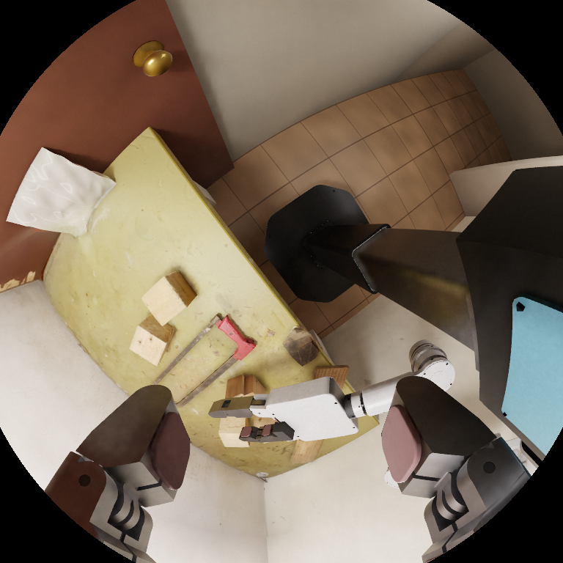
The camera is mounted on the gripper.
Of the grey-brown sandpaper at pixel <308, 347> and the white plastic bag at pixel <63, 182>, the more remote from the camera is the grey-brown sandpaper.
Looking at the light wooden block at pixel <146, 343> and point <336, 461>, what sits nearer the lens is the light wooden block at pixel <146, 343>.
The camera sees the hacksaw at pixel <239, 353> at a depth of 50.0 cm.
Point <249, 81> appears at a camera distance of 48.6 cm.
